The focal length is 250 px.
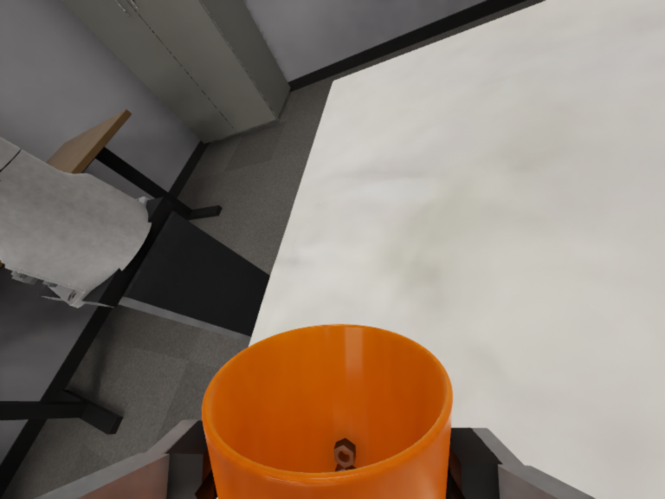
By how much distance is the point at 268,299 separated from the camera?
0.287 meters

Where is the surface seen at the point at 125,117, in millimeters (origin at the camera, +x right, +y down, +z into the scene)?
(-1044, -665, 1258)

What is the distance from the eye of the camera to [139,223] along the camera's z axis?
35.8cm

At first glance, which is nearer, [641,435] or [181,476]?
[181,476]

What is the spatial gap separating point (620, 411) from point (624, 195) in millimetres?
156

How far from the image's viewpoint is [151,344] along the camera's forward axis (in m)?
1.423

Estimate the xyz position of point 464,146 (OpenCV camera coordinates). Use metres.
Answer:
(0.148, -0.115, 0.279)

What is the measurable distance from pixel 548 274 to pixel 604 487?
0.123 m

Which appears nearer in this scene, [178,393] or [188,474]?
[188,474]

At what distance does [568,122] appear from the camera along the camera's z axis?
0.242m

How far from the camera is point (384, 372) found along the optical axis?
94mm

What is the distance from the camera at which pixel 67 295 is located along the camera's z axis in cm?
35.1

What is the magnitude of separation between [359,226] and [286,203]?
1328mm

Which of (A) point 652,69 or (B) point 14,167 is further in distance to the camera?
(B) point 14,167

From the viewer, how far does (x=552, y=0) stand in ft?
1.111

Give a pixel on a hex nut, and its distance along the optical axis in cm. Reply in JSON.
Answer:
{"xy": [347, 445], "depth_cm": 9.7}

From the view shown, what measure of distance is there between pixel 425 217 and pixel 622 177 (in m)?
0.150

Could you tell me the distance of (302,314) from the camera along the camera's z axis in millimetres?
260
